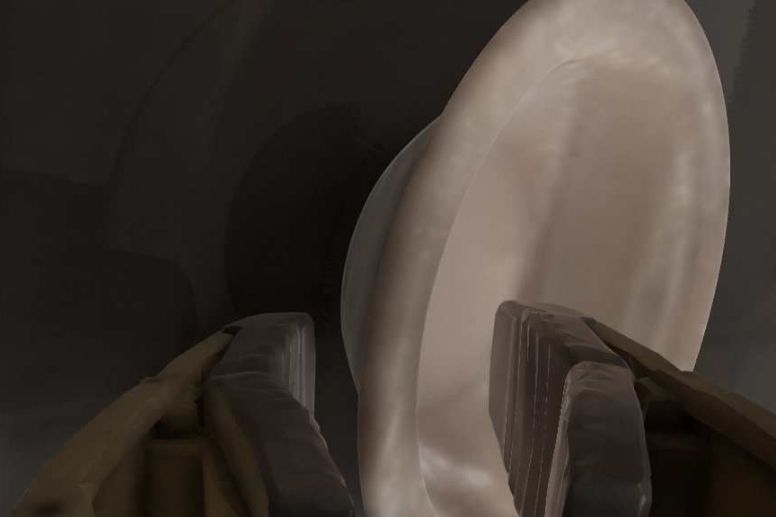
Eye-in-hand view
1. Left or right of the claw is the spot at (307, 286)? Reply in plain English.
Relative to the gripper, the spot at (307, 286) is on the left.
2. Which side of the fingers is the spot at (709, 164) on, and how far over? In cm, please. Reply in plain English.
Laterally, the spot at (709, 164) lies away from the gripper tips by 8.6 cm to the right.
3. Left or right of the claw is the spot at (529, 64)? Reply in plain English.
To grasp the spot at (529, 64), the jaws have to slide right.
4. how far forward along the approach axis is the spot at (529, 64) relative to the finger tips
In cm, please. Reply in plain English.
In the pointing direction, the distance still to close between the jaws and the spot at (529, 64) is 0.5 cm.
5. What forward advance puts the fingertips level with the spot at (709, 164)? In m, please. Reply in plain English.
The fingertips would draw even with the spot at (709, 164) after a forward move of 0.071 m.
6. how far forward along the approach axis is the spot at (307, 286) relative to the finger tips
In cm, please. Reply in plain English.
Moving straight along its axis, the tool tip reaches the level of the spot at (307, 286) after 2.8 cm.
